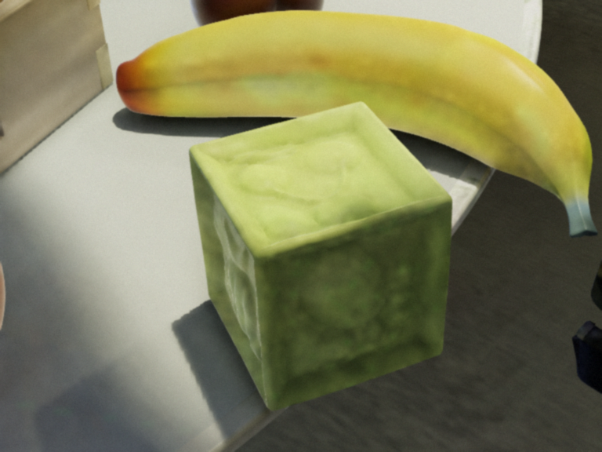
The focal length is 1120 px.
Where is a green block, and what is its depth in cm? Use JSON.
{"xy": [317, 293], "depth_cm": 28.5}
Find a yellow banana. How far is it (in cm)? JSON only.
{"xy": [197, 78], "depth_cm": 40.3}
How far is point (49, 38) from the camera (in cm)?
40.5
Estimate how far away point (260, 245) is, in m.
0.273
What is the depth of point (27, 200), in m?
0.387
